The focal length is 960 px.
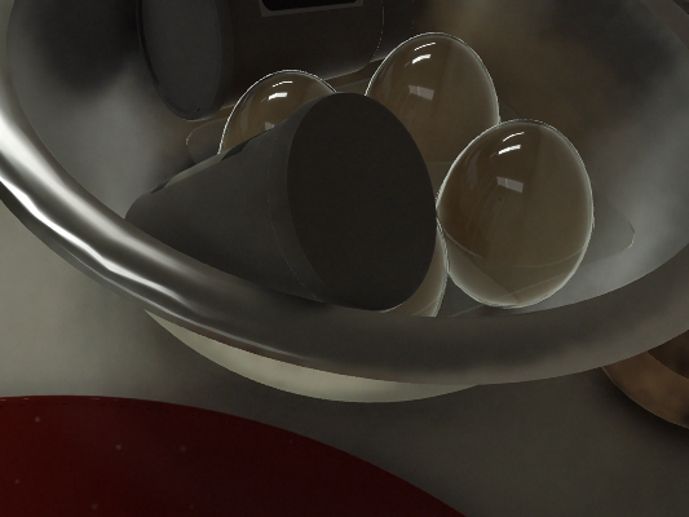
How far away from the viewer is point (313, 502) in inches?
7.72

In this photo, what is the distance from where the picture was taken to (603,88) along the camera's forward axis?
10.79 inches

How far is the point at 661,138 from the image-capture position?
9.91 inches

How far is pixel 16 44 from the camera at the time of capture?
0.691 feet

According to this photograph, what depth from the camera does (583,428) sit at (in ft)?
0.81

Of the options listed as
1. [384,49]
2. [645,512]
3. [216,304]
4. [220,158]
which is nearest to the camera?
[216,304]

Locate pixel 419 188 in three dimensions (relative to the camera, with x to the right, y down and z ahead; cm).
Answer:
(1.5, -1.4, 18.9)

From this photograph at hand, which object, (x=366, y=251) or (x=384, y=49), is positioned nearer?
(x=366, y=251)

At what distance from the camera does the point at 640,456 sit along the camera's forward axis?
0.804ft

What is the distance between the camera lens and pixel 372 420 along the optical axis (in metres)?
0.24

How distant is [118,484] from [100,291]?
0.07 metres

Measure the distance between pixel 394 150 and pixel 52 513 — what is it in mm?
98

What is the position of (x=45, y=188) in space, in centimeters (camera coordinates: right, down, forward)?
(-5.5, -1.3, 17.5)

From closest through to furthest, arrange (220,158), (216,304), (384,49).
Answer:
(216,304) → (220,158) → (384,49)

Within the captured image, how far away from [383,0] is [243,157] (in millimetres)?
108

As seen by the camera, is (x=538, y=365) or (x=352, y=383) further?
(x=352, y=383)

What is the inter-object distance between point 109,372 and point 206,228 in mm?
70

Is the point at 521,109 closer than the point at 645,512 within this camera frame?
No

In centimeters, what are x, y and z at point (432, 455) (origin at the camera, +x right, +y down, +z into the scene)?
(2.1, 4.8, 23.5)

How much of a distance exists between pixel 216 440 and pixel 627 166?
13.6 cm

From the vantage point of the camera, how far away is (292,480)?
0.650 ft

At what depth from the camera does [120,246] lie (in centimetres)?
16.8

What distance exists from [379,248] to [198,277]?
34 millimetres
